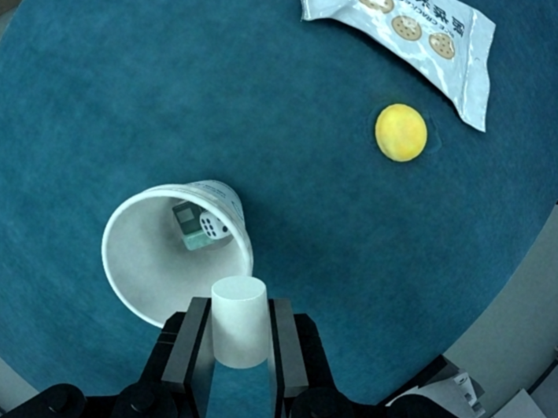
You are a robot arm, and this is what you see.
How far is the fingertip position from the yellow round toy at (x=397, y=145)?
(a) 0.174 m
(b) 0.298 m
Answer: (a)
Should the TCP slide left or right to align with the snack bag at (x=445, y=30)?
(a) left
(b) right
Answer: (b)
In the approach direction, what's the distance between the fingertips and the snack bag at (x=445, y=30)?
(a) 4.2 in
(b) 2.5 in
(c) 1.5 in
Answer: (a)
